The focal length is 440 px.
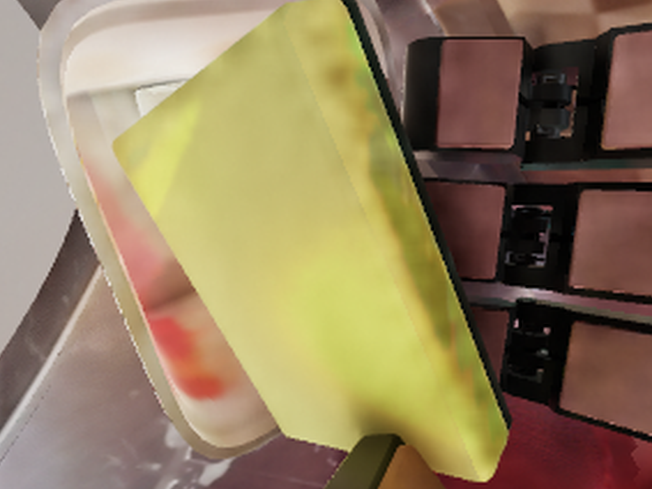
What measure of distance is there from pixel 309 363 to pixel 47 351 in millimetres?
165

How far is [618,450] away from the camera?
207 mm

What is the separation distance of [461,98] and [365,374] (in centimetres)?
6.8

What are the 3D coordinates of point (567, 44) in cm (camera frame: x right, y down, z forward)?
(5.7, -4.6, 11.0)

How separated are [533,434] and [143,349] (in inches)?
8.58

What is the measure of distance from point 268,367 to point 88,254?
0.464 feet

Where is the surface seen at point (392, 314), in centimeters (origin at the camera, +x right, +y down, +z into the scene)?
(1.3, 1.4, 8.5)

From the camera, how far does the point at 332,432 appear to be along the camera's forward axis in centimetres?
12.1

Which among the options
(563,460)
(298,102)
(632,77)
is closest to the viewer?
(298,102)

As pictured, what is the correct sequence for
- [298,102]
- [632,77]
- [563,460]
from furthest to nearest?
[563,460] > [632,77] > [298,102]

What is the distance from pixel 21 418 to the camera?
0.20m

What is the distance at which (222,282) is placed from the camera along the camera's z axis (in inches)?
4.56

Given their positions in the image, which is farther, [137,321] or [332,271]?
[137,321]

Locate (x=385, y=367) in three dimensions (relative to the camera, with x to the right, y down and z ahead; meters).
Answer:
(0.013, 0.028, 0.094)

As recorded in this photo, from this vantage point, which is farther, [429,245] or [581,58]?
[581,58]

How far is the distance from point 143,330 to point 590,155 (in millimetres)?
119

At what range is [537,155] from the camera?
11.3 cm

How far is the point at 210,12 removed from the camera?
5.03 inches

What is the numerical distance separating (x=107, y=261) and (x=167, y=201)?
21 millimetres

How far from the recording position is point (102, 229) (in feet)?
0.35

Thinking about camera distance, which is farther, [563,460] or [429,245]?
[563,460]

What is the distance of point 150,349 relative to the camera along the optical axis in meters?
0.12

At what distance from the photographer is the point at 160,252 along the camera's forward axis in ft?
0.75
